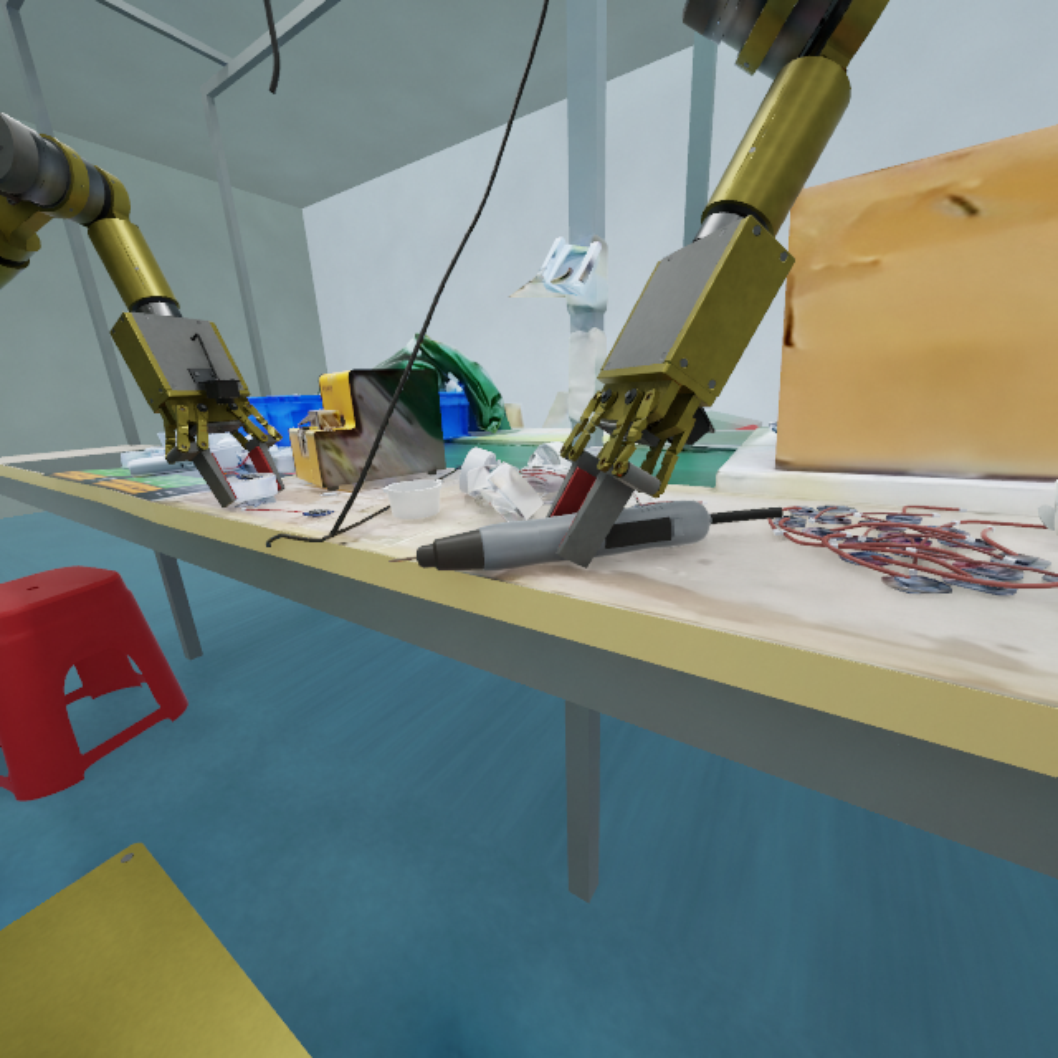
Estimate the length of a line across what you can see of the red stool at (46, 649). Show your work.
Physical span ≈ 48.5 cm
Edges: (12, 580), (100, 757)
Span in pixels = √((100 − 12)² + (757 − 580)²) = 198 px
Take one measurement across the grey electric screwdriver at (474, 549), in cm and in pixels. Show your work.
Physical span ≈ 11.2 cm
Edges: (388, 560), (563, 538)
Span in pixels = √((563 − 388)² + (560 − 538)²) = 176 px
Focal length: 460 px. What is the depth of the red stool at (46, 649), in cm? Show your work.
Depth = focal length × physical span ÷ span in pixels = 460 × 48.5 ÷ 198 = 112.7 cm
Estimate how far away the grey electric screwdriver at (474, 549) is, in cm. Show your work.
Depth = focal length × physical span ÷ span in pixels = 460 × 11.2 ÷ 176 = 29.3 cm
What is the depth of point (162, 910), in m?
0.529
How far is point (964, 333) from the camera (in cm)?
38.9
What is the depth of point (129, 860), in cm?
58.8
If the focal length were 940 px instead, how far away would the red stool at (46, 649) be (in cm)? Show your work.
Depth = focal length × physical span ÷ span in pixels = 940 × 48.5 ÷ 198 = 230.3 cm
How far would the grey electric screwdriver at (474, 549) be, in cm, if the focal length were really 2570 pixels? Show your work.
Depth = focal length × physical span ÷ span in pixels = 2570 × 11.2 ÷ 176 = 163.5 cm
